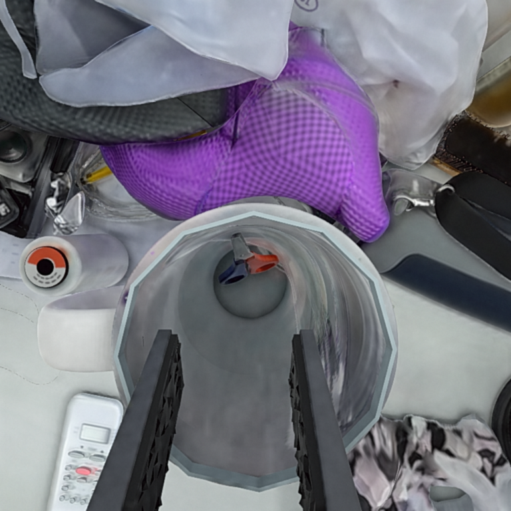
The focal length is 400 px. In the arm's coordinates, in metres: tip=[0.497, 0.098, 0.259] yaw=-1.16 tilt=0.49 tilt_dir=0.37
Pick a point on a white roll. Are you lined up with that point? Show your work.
White roll: at (63, 273)
Going straight down, the gripper lands at: (243, 282)
Offset right in the image ≈ -0.122 m
Offset up in the image ≈ 0.018 m
Image right, in the arm's axes = (cos(yaw), sin(yaw)) = (cos(-1.16), sin(-1.16)) = (0.399, -0.917)
Image up, in the arm's axes = (-sin(yaw), cos(yaw)) = (0.917, 0.399)
Move = offset right × image right + offset up × image up = -0.122 × (0.399, -0.917) + 0.018 × (0.917, 0.399) = (-0.032, 0.119) m
Target = tip + move = (0.497, 0.098) + (-0.032, 0.119) = (0.465, 0.217) m
Length of the move = √((-0.032)² + 0.119²) = 0.123 m
Lined up (within 0.02 m)? 0.123 ≥ 0.02, so no
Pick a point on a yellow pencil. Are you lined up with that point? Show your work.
Yellow pencil: at (107, 171)
Going straight down, the gripper lands at: (243, 282)
Offset right in the image ≈ -0.126 m
Offset up in the image ≈ 0.105 m
Image right, in the arm's axes = (cos(yaw), sin(yaw)) = (cos(-1.16), sin(-1.16)) = (0.399, -0.917)
Image up, in the arm's axes = (-sin(yaw), cos(yaw)) = (0.917, 0.399)
Move = offset right × image right + offset up × image up = -0.126 × (0.399, -0.917) + 0.105 × (0.917, 0.399) = (0.046, 0.157) m
Target = tip + move = (0.497, 0.098) + (0.046, 0.157) = (0.543, 0.255) m
Length of the move = √(0.046² + 0.157²) = 0.164 m
Lined up (within 0.02 m)? 0.164 ≥ 0.02, so no
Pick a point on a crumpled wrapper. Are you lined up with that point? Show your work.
Crumpled wrapper: at (54, 205)
Going straight down, the gripper lands at: (243, 282)
Offset right in the image ≈ -0.158 m
Offset up in the image ≈ 0.070 m
Image right, in the arm's axes = (cos(yaw), sin(yaw)) = (cos(-1.16), sin(-1.16)) = (0.399, -0.917)
Image up, in the arm's axes = (-sin(yaw), cos(yaw)) = (0.917, 0.399)
Move = offset right × image right + offset up × image up = -0.158 × (0.399, -0.917) + 0.070 × (0.917, 0.399) = (0.001, 0.173) m
Target = tip + move = (0.497, 0.098) + (0.001, 0.173) = (0.498, 0.271) m
Length of the move = √(0.001² + 0.173²) = 0.173 m
Lined up (within 0.02 m)? 0.173 ≥ 0.02, so no
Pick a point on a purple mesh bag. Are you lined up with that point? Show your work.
Purple mesh bag: at (332, 159)
Going straight down, the gripper lands at: (243, 282)
Offset right in the image ≈ 0.060 m
Offset up in the image ≈ 0.093 m
Image right, in the arm's axes = (cos(yaw), sin(yaw)) = (cos(-1.16), sin(-1.16)) = (0.399, -0.917)
Image up, in the arm's axes = (-sin(yaw), cos(yaw)) = (0.917, 0.399)
Move = offset right × image right + offset up × image up = 0.060 × (0.399, -0.917) + 0.093 × (0.917, 0.399) = (0.109, -0.018) m
Target = tip + move = (0.497, 0.098) + (0.109, -0.018) = (0.606, 0.080) m
Length of the move = √(0.109² + (-0.018)²) = 0.110 m
Lined up (within 0.02 m)? 0.110 ≥ 0.02, so no
